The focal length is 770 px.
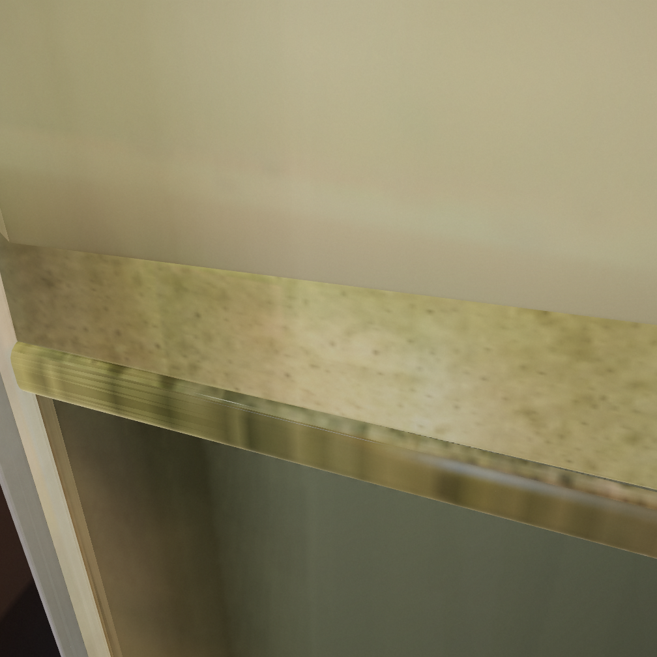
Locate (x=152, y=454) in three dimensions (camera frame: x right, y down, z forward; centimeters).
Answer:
(-9.6, 6.9, 42.0)

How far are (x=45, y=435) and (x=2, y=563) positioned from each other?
0.191m

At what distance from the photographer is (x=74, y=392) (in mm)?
402

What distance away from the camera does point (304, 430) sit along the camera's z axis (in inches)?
14.04

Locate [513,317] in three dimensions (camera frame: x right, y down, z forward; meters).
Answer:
(0.070, -0.004, 0.293)

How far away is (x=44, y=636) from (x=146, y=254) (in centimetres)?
16.1

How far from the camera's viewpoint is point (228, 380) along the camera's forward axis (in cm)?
36.6

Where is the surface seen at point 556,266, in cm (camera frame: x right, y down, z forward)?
(8.2, -2.2, 27.6)

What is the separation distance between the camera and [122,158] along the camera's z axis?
0.320 metres

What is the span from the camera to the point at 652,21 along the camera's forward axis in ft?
0.735

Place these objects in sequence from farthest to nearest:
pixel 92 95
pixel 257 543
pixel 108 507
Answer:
pixel 108 507 → pixel 257 543 → pixel 92 95

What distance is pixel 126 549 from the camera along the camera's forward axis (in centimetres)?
48.2

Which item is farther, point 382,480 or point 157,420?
point 157,420

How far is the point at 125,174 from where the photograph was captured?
324 mm

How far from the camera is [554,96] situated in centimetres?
24.5

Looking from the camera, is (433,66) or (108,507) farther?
(108,507)

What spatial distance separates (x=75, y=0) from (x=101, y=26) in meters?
0.013

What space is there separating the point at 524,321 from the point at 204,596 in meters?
0.293

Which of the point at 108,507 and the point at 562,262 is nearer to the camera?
the point at 562,262

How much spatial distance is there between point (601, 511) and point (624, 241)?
120mm

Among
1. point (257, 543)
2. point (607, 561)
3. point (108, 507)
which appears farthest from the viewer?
point (108, 507)

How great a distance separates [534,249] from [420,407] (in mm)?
91

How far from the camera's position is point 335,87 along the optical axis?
27.0 centimetres
